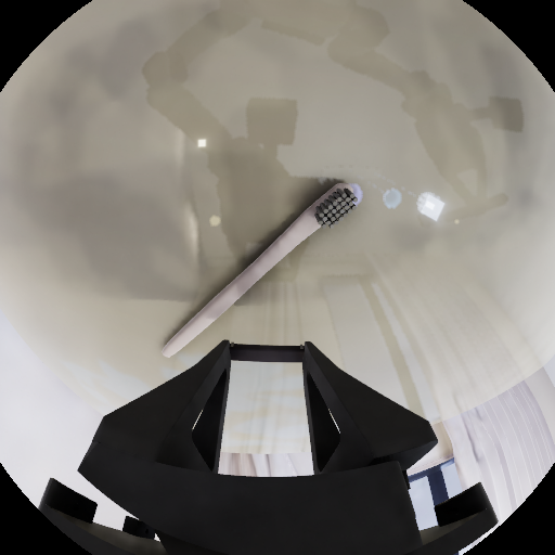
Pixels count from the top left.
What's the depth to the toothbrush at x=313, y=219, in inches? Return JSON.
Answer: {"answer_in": 4.0}
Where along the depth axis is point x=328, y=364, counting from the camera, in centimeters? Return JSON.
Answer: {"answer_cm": 8.1}
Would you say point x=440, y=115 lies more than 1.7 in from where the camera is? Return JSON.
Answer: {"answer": true}
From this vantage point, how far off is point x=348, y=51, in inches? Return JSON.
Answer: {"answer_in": 2.3}
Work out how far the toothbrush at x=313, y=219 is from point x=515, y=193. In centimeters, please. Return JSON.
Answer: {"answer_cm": 15.3}
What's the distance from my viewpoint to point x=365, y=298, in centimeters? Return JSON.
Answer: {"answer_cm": 14.0}
